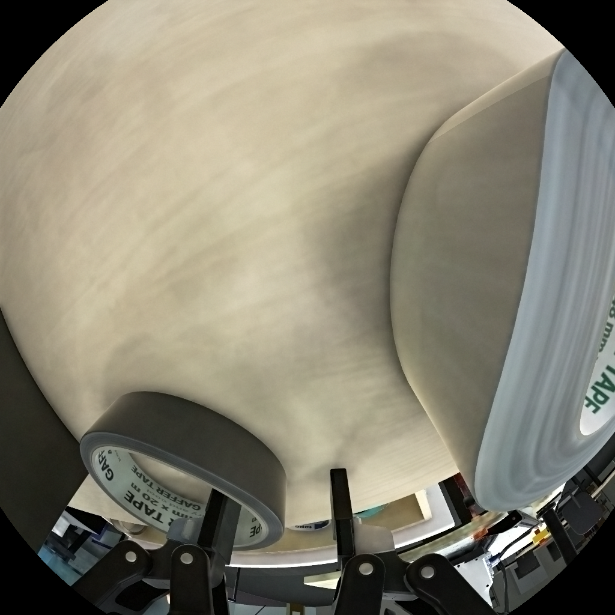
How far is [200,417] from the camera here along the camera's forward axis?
0.074 meters

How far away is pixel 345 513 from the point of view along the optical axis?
2.55 inches

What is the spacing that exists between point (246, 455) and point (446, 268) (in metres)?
0.079

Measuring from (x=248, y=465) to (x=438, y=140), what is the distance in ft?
0.356

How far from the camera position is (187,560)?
0.041 metres

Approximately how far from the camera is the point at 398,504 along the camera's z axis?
292mm

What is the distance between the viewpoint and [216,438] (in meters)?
0.070

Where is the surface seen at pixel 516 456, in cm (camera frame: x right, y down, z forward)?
(3.9, 2.8, 3.0)

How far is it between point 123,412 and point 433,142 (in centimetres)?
12.6

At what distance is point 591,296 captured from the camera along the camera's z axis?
2.1 centimetres

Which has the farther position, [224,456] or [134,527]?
[134,527]

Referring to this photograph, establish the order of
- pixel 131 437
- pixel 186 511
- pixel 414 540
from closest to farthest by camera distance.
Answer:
pixel 131 437
pixel 186 511
pixel 414 540

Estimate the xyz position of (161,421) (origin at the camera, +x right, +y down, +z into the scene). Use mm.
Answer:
(-47, 36, 65)

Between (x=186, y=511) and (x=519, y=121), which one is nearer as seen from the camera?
(x=519, y=121)

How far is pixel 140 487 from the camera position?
8.9cm

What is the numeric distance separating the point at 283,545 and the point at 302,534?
0.039 meters

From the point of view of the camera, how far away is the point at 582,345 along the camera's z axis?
0.076 feet
